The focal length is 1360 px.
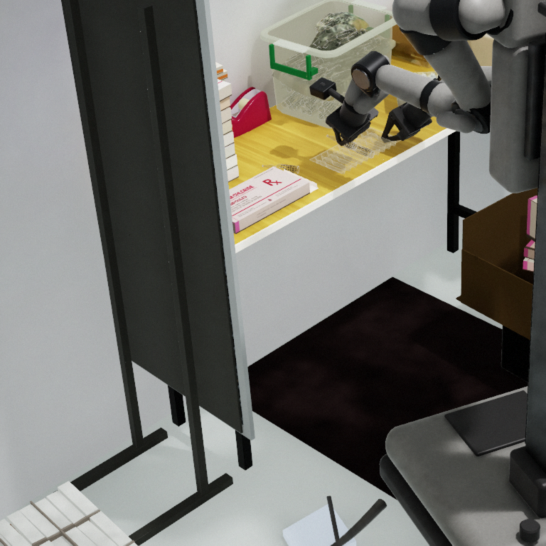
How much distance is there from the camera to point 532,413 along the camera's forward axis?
8.708 feet

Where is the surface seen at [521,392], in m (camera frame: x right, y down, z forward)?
(0.551, 0.264, 3.007)

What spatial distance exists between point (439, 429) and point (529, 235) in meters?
0.653

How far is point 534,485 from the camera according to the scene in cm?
265.9

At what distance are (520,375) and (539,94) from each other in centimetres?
119.9

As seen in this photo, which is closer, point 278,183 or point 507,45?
point 507,45

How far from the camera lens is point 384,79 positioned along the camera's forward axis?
2658mm

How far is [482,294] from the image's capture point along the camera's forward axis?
324.9cm

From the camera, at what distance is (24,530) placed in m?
2.444

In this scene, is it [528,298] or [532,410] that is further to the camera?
[528,298]

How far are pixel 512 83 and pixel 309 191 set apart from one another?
0.629 m

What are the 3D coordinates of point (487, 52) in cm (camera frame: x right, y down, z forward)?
(50.0, -51.4, 316.4)

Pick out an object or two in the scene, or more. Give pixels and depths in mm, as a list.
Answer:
- red tape dispenser (250, 109): 3084 mm

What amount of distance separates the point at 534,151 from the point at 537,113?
7.5cm

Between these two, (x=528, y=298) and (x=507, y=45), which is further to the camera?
(x=528, y=298)

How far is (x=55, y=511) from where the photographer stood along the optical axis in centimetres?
248.4

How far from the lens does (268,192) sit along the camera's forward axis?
9.191ft

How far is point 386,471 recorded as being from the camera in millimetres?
2976
